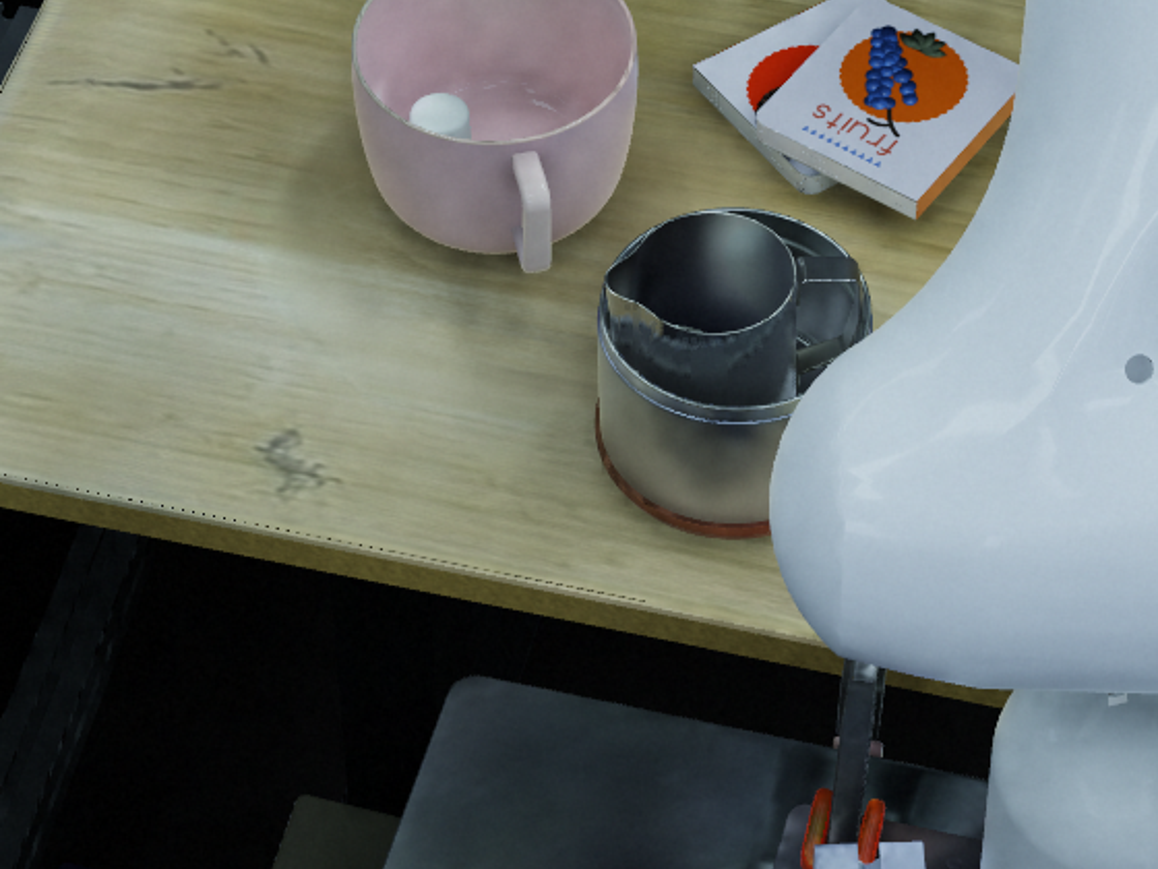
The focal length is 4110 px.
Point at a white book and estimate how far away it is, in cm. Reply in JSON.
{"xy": [896, 123], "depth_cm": 185.8}
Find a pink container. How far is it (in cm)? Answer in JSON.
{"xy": [555, 46], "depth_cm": 188.0}
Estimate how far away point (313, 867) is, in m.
2.288
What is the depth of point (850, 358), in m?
1.228
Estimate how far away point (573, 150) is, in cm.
177.9
